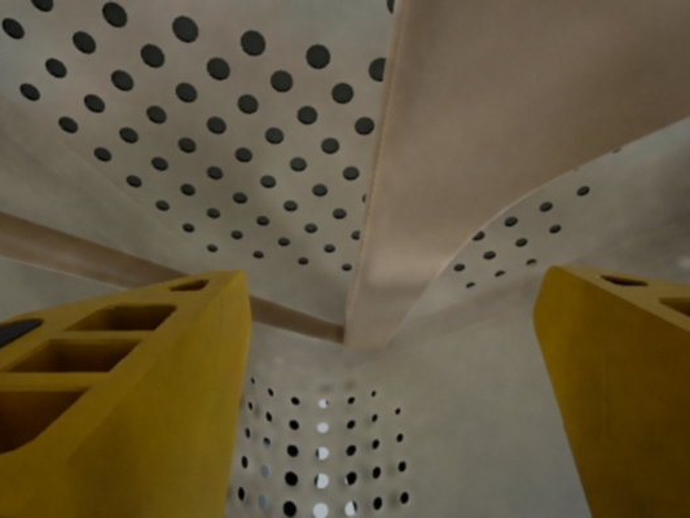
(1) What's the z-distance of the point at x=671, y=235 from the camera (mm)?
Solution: 193 millimeters
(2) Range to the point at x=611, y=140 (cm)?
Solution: 5.4 centimeters
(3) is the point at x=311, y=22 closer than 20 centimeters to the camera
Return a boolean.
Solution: True
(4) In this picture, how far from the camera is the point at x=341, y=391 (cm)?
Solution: 23.9 centimeters
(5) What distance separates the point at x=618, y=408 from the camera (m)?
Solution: 0.069 meters
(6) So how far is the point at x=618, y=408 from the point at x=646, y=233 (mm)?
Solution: 156 millimeters
